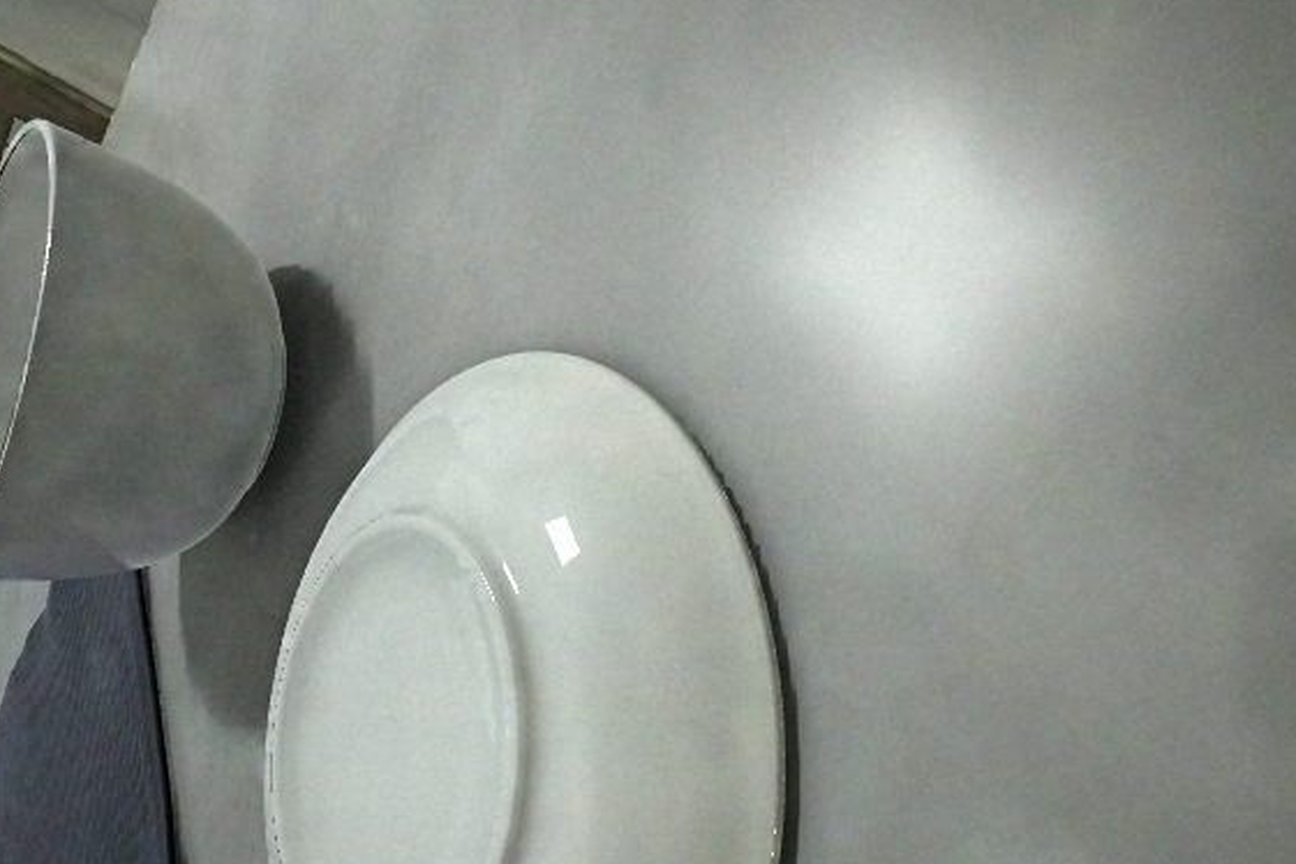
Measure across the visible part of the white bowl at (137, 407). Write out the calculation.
Physical span ~ 13.3 cm
Edge pixels: (67, 579), (158, 173)
Span in pixels = sqrt((158 - 67)**2 + (579 - 173)**2) = 416 px
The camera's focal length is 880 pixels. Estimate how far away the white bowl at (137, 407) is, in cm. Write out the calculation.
Distance = focal length * physical span / span in pixels = 880 * 13.3 / 416 = 28.1 cm
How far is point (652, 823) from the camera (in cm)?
15.7
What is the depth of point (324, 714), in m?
0.224
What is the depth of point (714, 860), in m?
0.155
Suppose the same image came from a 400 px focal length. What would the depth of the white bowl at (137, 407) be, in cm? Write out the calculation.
Distance = focal length * physical span / span in pixels = 400 * 13.3 / 416 = 12.8 cm
